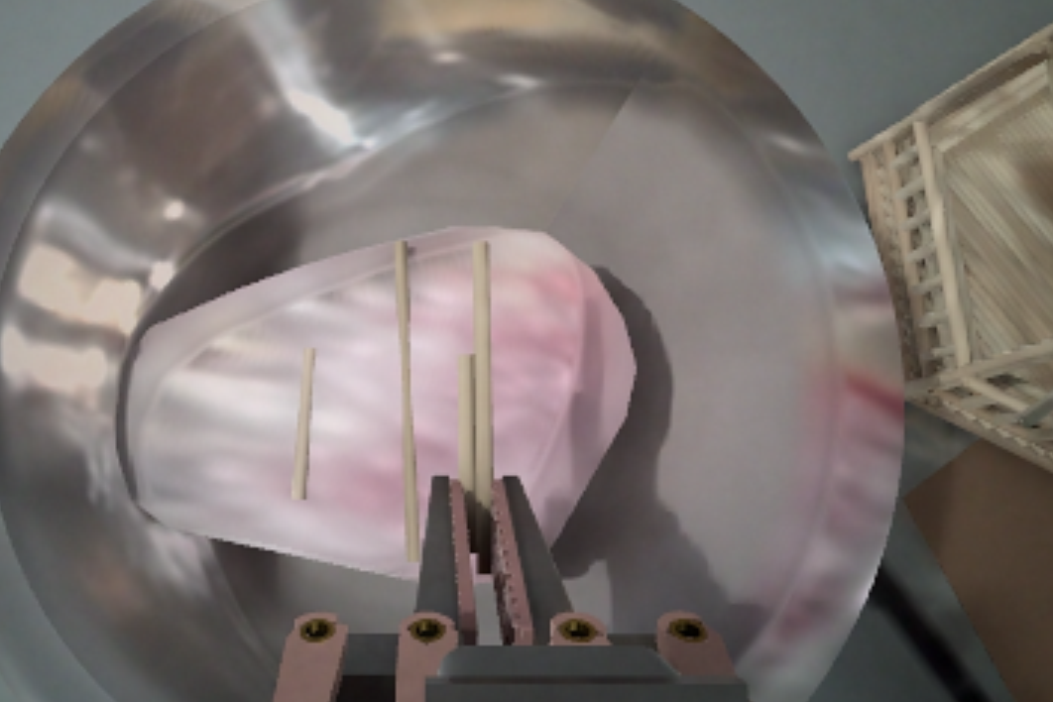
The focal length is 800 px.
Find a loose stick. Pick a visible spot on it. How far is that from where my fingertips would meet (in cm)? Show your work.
Where the fingertips would meet: at (475, 517), depth ≈ 19.7 cm
Loose stick: at (480, 292), depth ≈ 20.3 cm
Forward = object depth − fingertip depth = 20.3 − 19.7 = 0.6 cm
Right of the fingertips ≈ 0.2 cm
Down from the fingertips ≈ -5.6 cm
Total distance = √(forward² + right² + down²) = √(0.6² + 0.2² + (-5.6)²) = 5.6 cm
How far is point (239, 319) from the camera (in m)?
0.266
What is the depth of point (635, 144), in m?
0.268
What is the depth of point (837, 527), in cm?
21.3
